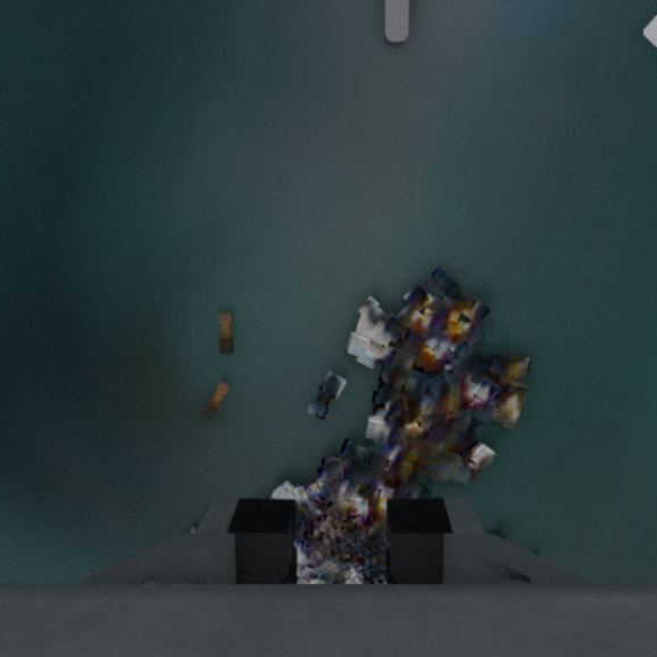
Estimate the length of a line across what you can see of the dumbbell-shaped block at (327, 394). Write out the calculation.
True size ≈ 2.1 cm
Edge pixels: (315, 416), (338, 375)
Size in the image = √((338 − 315)² + (416 − 375)²) = 47 px
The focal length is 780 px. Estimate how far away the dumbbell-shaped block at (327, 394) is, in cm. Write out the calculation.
Depth = focal length × true size / size in the image = 780 × 2.1 / 47 = 34.9 cm
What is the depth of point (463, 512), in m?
0.13
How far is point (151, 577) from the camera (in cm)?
10.4
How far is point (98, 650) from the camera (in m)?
0.07
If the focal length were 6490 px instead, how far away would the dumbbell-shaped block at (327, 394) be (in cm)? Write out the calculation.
Depth = focal length × true size / size in the image = 6490 × 2.1 / 47 = 290.0 cm
